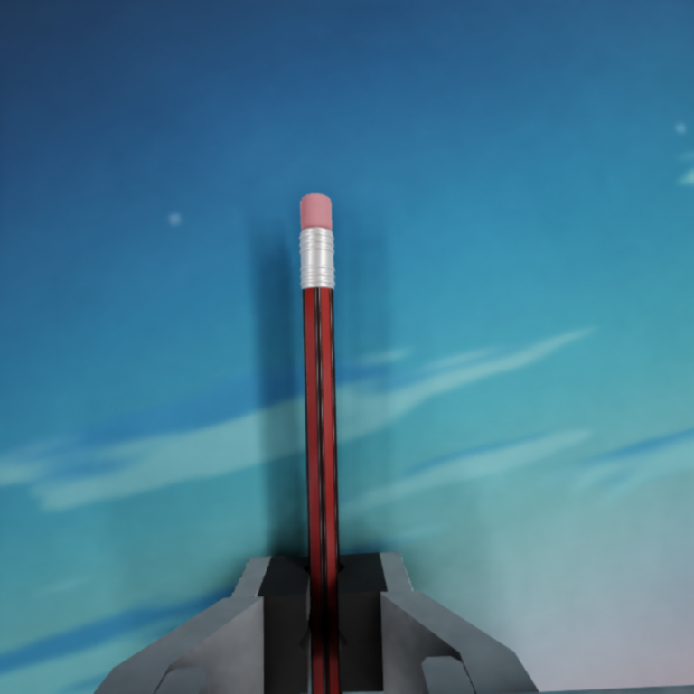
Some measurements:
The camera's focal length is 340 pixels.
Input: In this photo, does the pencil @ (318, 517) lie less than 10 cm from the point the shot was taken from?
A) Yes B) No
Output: A)
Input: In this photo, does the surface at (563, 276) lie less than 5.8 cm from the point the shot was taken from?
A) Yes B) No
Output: B)
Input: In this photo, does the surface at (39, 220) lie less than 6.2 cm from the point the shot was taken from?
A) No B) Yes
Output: A)
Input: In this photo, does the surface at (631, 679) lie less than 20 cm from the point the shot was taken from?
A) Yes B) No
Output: A)
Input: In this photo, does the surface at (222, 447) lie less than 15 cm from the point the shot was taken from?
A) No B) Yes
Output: B)
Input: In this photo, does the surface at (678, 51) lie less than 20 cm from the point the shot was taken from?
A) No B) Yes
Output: B)
